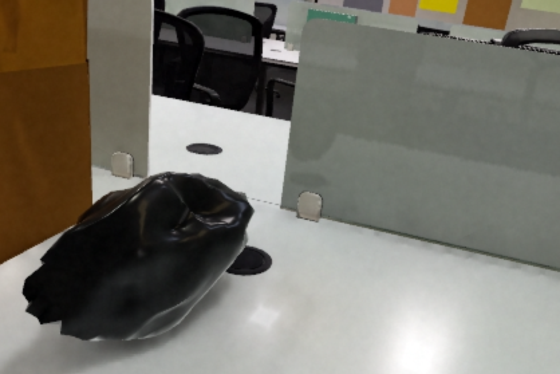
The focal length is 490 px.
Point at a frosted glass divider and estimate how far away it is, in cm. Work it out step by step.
Position in the image: (532, 123)
Edge pixels: (464, 246), (495, 45)
Span in the image = √((495 − 464)² + (246 − 45)²) = 203 px
True span ≈ 29.6 cm
Depth = focal length × true span ÷ span in the image = 490 × 29.6 ÷ 203 = 71.4 cm
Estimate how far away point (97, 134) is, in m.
0.85
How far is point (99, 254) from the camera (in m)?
0.42
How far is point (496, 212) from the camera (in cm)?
73.4
